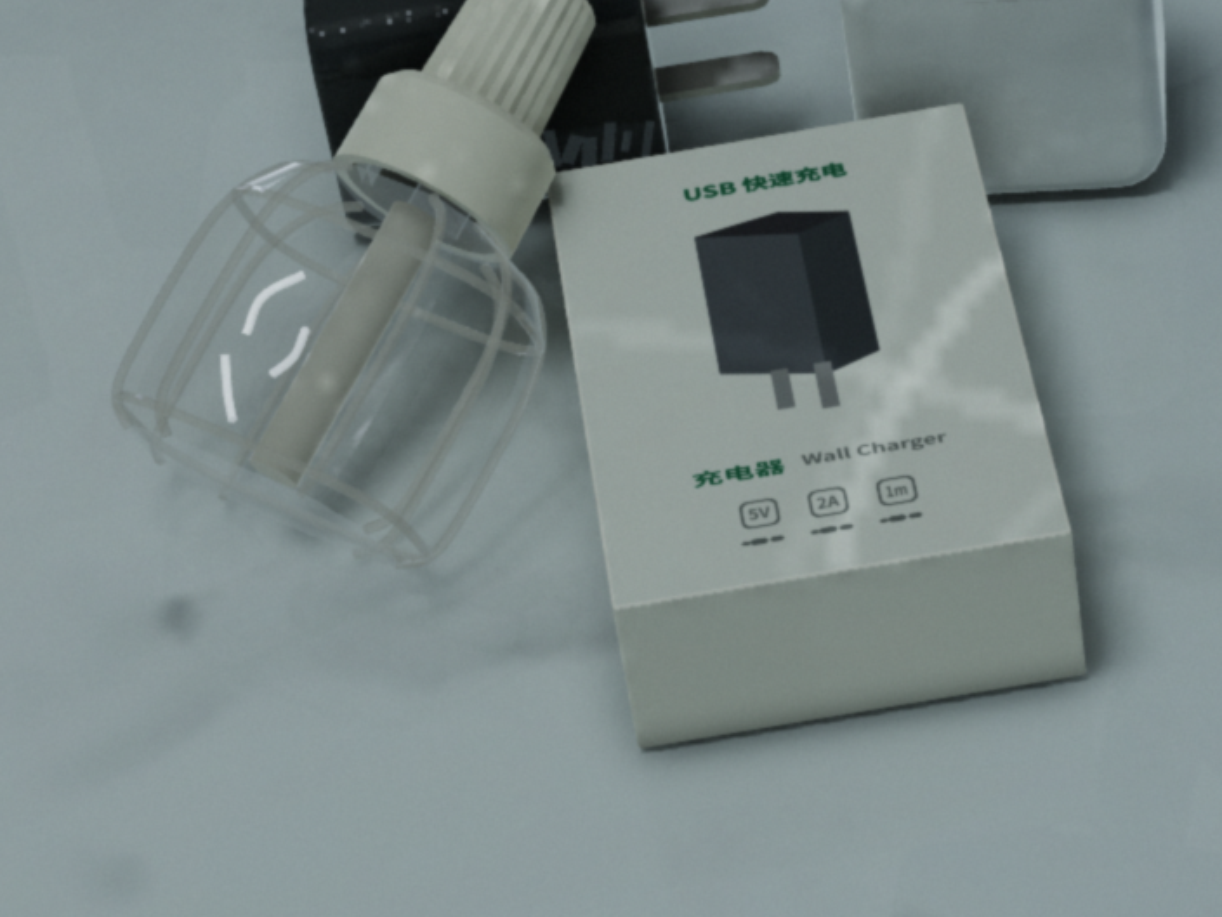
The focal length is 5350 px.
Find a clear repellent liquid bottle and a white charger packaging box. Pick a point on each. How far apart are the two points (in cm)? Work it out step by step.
Clear repellent liquid bottle: at (295, 303), depth ≈ 64.7 cm
White charger packaging box: at (778, 417), depth ≈ 62.9 cm
Offset in the image plane ≈ 5.8 cm
Depth offset = 64.7 - 62.9 = 1.8 cm
Straight-line distance = sqrt(offset in the image plane^2 + depth offset^2) = sqrt(5.8^2 + 1.8^2) = 6.1 cm
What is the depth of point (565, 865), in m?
0.614
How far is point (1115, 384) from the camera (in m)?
0.659
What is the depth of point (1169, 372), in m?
0.659
